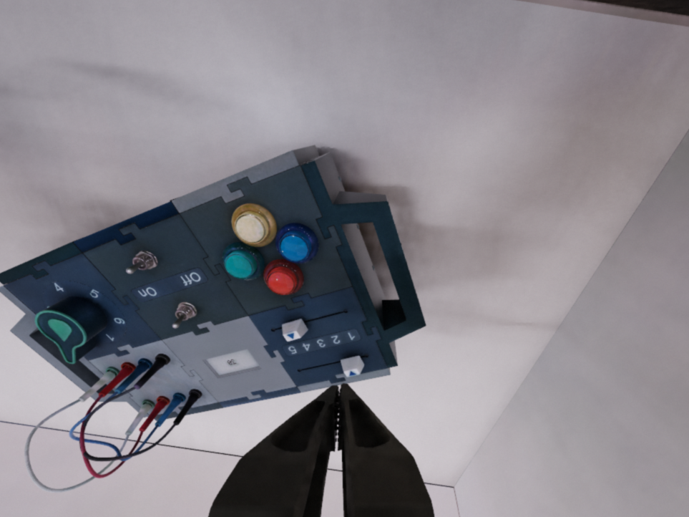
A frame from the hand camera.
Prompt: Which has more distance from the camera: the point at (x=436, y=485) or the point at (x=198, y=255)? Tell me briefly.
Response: Probably the point at (x=436, y=485).

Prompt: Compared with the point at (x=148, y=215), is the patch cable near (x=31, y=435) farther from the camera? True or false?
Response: true

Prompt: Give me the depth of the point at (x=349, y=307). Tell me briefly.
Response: 22 cm.

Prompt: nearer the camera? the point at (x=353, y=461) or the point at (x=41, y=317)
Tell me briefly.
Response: It looks like the point at (x=353, y=461) is nearer.

